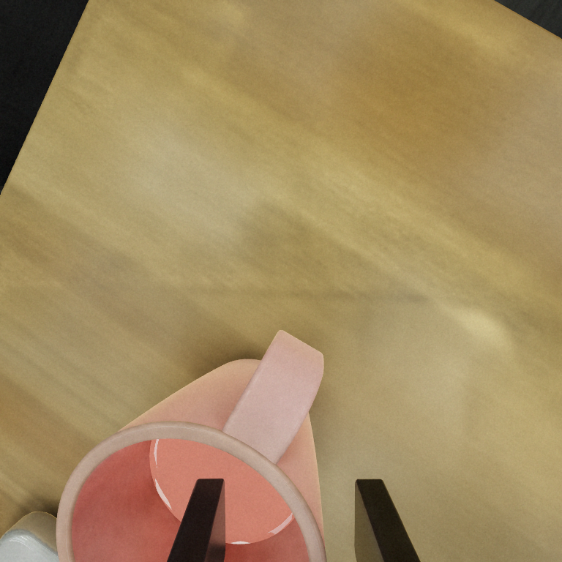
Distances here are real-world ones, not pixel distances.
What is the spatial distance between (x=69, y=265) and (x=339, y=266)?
4.57 inches

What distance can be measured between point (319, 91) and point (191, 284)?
8.9 cm

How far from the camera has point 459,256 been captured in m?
0.120

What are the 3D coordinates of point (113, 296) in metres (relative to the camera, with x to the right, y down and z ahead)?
(-0.073, 0.007, 0.142)

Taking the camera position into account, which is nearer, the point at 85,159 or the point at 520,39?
the point at 520,39

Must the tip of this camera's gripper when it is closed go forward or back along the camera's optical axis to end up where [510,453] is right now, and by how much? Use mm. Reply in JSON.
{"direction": "forward", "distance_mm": 37}

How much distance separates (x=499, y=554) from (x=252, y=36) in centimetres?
22.1

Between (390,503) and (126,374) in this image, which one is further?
(126,374)

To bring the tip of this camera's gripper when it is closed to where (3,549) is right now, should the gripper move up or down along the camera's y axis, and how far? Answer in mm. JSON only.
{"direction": "down", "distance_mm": 55}

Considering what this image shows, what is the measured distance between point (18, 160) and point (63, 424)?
120 mm

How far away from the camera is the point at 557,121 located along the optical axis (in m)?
0.111

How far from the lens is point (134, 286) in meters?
0.140

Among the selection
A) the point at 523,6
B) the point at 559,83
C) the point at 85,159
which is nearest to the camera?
the point at 559,83

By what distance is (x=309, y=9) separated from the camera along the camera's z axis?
11.9 cm

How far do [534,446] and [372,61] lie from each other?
6.04 inches

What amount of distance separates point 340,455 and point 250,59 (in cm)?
15.9

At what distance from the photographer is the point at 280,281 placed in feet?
0.429

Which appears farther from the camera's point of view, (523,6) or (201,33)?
(523,6)

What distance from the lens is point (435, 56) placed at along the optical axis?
11.5cm

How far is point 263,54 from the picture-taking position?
12.3cm

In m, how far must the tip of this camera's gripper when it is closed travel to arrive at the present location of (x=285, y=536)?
0.019

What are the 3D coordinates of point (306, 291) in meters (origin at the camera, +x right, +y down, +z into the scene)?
(0.010, 0.004, 0.130)

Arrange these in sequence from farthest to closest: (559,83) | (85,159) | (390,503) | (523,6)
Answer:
(523,6) → (85,159) → (559,83) → (390,503)

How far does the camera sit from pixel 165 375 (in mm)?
143

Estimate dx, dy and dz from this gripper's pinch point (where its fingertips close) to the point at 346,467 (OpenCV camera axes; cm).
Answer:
(2.4, 1.5, 4.7)

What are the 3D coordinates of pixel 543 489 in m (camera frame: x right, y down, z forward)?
(0.099, 0.078, 0.124)

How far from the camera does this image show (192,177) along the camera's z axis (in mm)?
132
